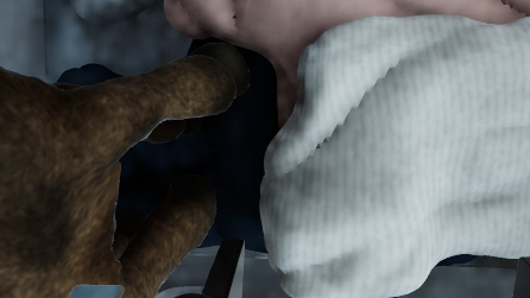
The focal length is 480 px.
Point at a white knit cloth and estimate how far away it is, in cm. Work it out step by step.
Location: (387, 175)
Endpoints: (417, 15), (417, 288)
Size in pixels = 288 - 15 = 273 px
Physical size ~ 12.3 cm
Distance = focal length * physical size / size in pixels = 480 * 12.3 / 273 = 21.6 cm
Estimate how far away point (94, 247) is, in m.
0.19
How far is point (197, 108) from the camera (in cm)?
22.0
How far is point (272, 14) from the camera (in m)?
0.23
